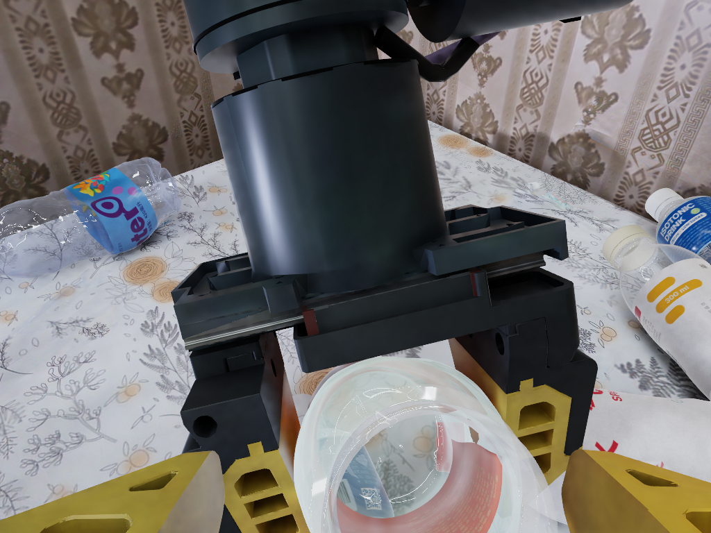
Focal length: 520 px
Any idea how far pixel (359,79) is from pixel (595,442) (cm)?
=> Approx. 26.1cm
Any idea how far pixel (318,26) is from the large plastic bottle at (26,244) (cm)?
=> Approx. 41.7cm
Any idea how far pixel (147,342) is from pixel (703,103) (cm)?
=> Approx. 52.2cm
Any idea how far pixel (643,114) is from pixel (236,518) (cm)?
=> Approx. 53.0cm
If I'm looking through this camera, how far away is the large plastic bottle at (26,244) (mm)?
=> Approx. 440mm
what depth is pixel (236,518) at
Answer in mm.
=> Approx. 144mm
